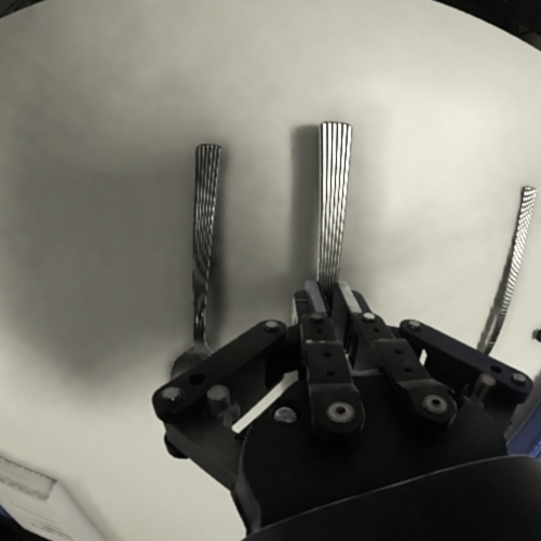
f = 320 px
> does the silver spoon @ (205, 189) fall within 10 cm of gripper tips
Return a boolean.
True
